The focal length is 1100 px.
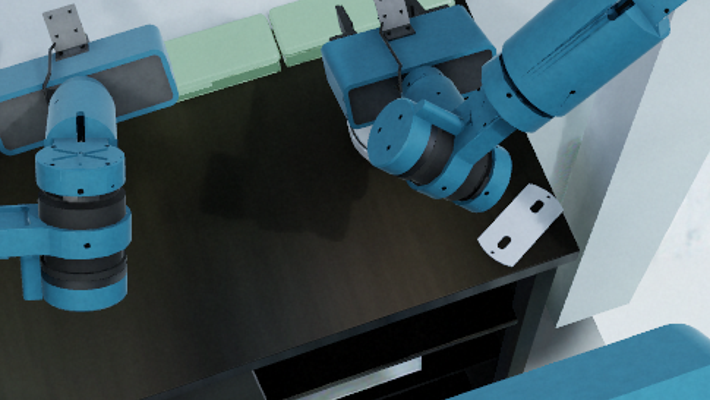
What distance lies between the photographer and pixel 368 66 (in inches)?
38.16

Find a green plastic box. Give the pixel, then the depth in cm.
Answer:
(191, 62), 111.0 cm

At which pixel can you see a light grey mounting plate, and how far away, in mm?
(511, 219), 1049 mm

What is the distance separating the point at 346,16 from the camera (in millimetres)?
1071

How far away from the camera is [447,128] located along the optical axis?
80.7 cm

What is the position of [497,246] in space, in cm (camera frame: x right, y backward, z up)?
(13.5, -103.8, -4.4)

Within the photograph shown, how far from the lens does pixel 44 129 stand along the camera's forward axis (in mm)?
851

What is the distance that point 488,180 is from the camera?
0.832 metres

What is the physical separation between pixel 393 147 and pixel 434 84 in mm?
145

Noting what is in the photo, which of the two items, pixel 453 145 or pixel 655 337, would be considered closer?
pixel 655 337

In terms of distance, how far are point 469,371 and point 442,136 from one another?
3.527 ft

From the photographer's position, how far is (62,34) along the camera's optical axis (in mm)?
900

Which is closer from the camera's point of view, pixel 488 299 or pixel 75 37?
pixel 75 37

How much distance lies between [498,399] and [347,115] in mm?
571

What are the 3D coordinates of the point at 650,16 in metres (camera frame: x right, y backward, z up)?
(0.191, -0.707, 0.119)

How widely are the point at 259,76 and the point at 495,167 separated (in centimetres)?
37.5

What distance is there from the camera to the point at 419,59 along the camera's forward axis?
96.4cm

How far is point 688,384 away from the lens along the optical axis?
0.402 meters

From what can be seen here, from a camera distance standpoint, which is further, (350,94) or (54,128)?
(350,94)
